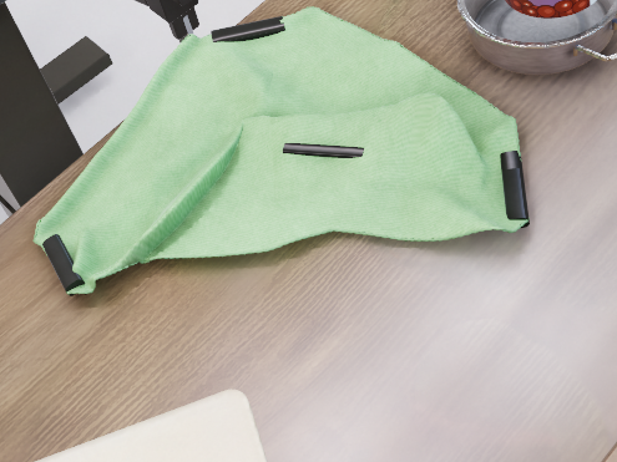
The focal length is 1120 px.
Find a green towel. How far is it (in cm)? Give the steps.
Pixel: (276, 121)
Endpoints: (86, 167), (497, 107)
Apparent span = √((497 − 86)² + (167 − 107)²) = 415 px
Actual span ≈ 25.3 cm
Depth = focal length × actual span ÷ apparent span = 1120 × 25.3 ÷ 415 = 68.3 cm
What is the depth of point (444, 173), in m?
0.63
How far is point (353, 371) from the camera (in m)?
0.57
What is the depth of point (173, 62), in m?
0.74
